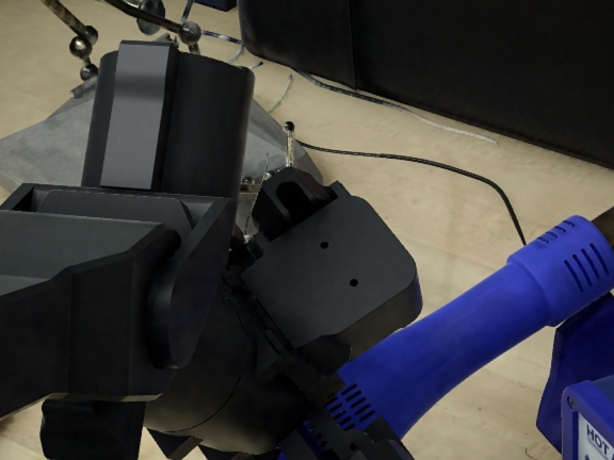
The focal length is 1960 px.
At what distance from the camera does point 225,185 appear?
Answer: 692mm.
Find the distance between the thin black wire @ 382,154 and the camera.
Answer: 1256mm.
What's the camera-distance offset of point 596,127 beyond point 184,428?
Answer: 498mm.
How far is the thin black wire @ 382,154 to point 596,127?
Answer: 140mm.
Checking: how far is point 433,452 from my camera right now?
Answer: 1006mm.
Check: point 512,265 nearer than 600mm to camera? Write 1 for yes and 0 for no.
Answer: 0
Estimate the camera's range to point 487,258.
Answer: 1151mm.
